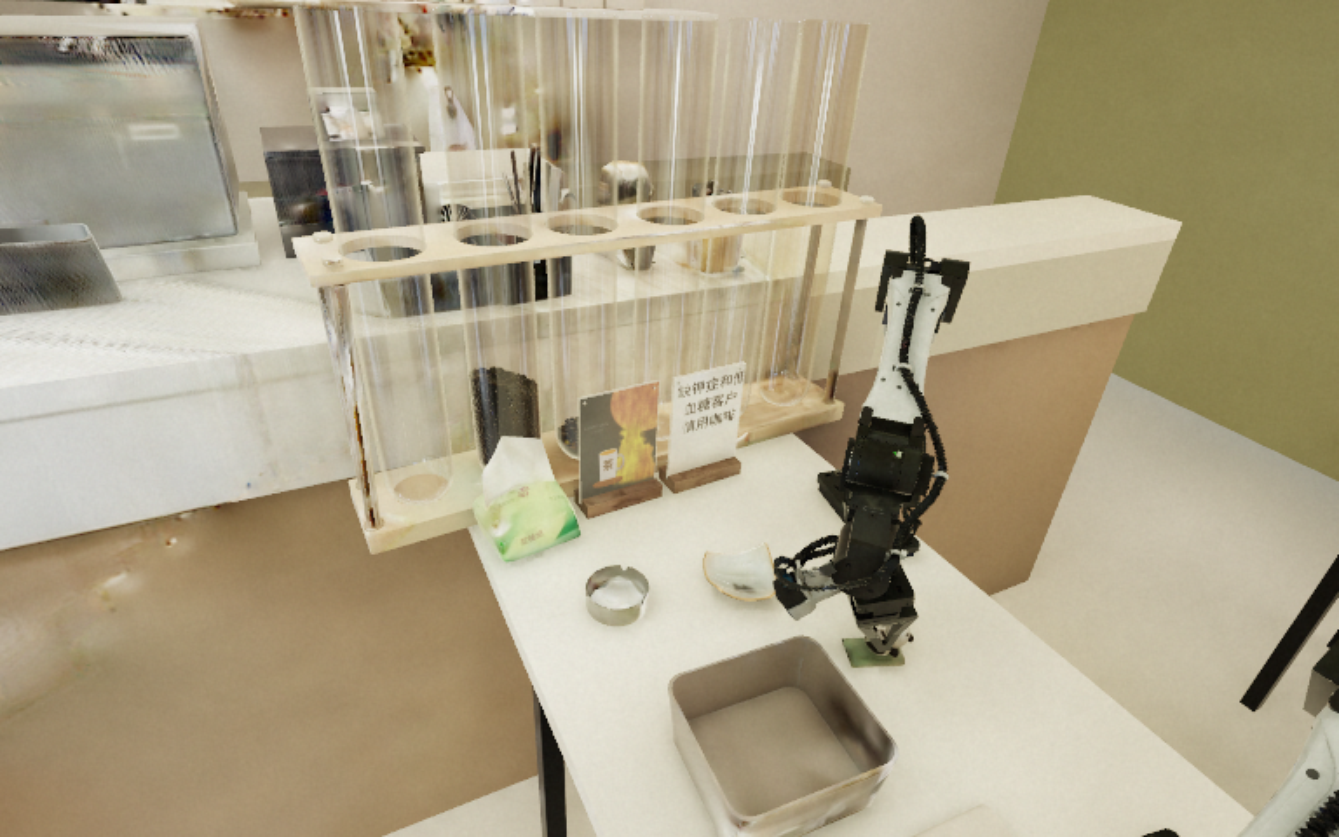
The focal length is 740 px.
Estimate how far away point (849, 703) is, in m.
0.784
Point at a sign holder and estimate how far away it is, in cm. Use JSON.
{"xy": [611, 483], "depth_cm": 113.1}
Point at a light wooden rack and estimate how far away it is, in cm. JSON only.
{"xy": [766, 417], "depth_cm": 133.5}
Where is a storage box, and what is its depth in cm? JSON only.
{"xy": [768, 710], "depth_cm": 83.3}
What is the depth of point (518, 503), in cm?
101.7
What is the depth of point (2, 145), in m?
1.100
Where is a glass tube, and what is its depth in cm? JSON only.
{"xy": [668, 72], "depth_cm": 94.9}
